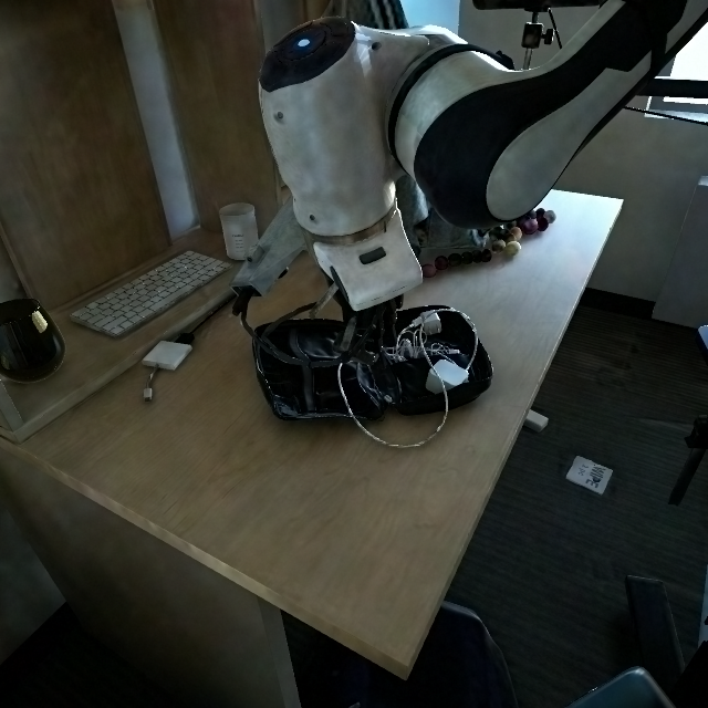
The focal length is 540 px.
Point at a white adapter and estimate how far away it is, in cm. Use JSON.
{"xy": [164, 349], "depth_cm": 84.3}
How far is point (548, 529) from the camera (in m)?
1.43
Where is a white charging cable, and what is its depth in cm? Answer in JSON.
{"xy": [419, 319], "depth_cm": 84.8}
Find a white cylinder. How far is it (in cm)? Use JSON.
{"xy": [242, 215], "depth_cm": 100.9}
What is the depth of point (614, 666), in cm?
115.6
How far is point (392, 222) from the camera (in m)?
0.45
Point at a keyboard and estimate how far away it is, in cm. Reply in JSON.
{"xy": [188, 267], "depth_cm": 103.1}
